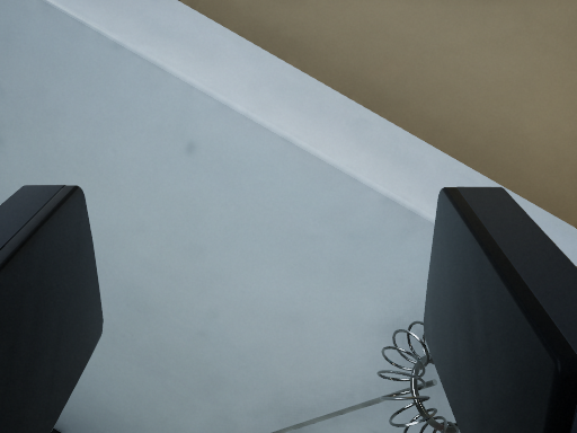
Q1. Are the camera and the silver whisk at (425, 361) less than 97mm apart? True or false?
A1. False

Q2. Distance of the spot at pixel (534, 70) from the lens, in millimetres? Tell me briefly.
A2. Roughly 319mm from the viewpoint.

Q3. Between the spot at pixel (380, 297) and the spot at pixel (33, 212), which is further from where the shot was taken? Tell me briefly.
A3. Farther: the spot at pixel (380, 297)

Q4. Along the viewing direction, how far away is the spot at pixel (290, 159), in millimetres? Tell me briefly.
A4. Approximately 184mm.

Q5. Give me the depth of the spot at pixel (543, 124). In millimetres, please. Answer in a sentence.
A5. It's about 336mm away.

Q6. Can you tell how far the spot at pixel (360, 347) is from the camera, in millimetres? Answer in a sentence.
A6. It's about 230mm away.

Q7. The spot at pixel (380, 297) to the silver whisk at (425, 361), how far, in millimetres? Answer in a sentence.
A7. I'd say 27mm.

